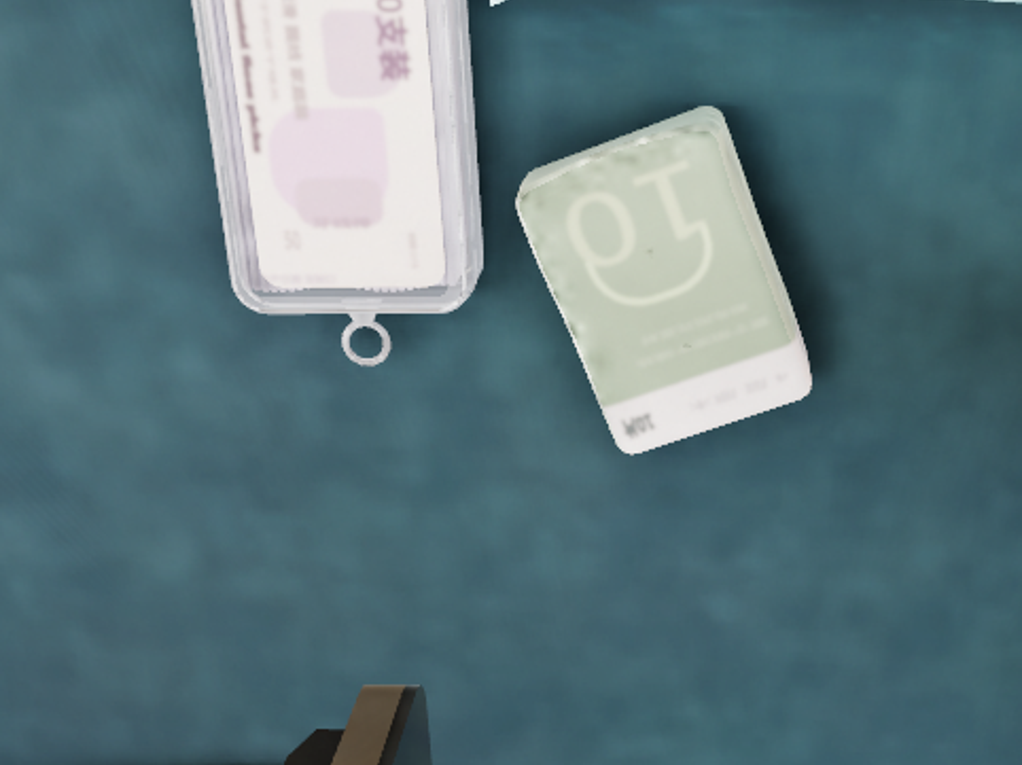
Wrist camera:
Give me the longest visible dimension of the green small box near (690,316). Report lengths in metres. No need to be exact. 0.07
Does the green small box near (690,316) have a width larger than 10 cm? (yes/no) No
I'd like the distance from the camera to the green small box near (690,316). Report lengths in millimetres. 311
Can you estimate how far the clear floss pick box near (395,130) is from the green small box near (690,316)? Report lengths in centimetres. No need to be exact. 8
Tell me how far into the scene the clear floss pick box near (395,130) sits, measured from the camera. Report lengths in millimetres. 295
